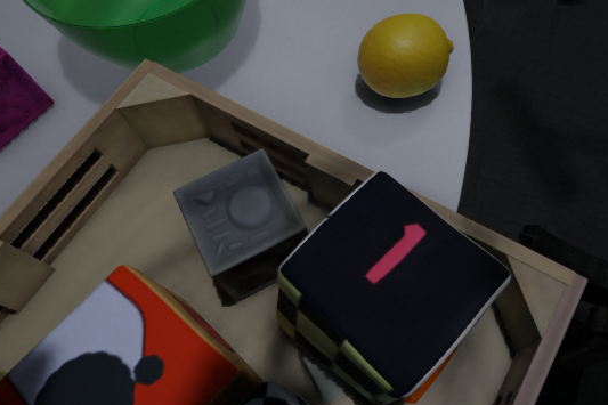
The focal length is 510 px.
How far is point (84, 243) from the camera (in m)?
0.32
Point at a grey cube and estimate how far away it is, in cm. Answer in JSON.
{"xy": [225, 219], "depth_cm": 26.6}
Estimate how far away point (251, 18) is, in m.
0.40
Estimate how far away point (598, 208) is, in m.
1.10
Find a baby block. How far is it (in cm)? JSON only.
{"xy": [359, 288], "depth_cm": 20.9}
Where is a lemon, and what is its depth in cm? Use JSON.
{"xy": [386, 63], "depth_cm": 31.8}
